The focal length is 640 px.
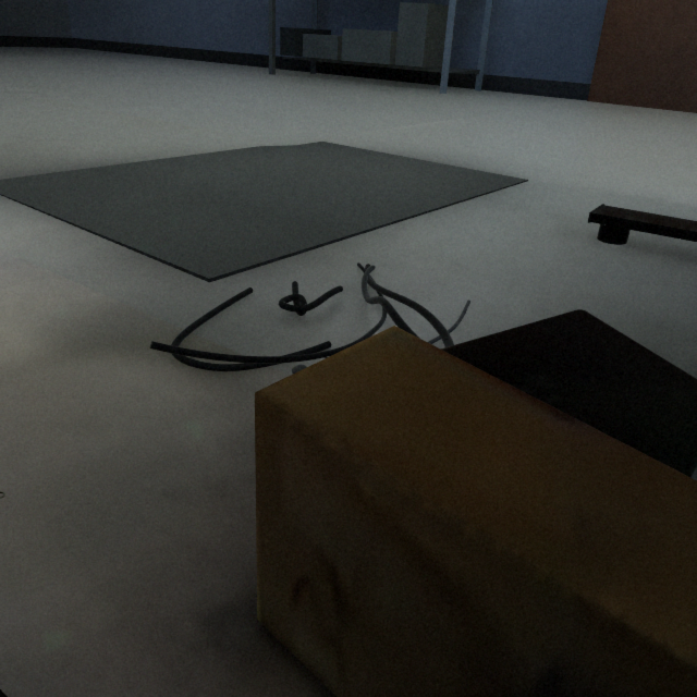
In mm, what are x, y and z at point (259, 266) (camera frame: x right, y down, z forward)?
(-110, -102, 797)

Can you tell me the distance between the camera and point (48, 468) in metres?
0.424

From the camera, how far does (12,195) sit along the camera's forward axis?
1025 millimetres

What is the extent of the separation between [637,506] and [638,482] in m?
0.014

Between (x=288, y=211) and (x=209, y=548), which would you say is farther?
(x=288, y=211)

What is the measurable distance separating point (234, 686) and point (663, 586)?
0.199m

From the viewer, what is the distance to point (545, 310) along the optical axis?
71.8 centimetres

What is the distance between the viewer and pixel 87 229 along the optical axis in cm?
88.4

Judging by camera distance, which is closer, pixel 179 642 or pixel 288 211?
pixel 179 642

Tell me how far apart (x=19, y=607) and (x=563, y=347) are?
316 millimetres

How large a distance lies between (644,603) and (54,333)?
0.560 metres

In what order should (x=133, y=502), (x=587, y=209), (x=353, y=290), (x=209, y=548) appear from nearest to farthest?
(x=209, y=548)
(x=133, y=502)
(x=353, y=290)
(x=587, y=209)

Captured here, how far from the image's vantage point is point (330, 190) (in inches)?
46.41

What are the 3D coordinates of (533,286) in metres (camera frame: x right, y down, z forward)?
(0.225, -0.075, 0.785)

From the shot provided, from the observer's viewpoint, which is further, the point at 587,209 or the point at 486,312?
the point at 587,209

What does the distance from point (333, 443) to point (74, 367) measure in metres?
0.384

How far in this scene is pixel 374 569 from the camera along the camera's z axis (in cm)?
24.1

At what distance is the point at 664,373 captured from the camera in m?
0.337

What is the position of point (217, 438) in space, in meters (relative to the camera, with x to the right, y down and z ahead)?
(-0.095, 0.065, 0.465)

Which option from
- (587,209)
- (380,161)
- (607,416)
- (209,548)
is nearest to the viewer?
(607,416)

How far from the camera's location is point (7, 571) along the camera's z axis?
1.132ft

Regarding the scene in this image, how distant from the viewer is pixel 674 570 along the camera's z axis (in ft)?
0.611

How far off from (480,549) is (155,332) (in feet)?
1.572
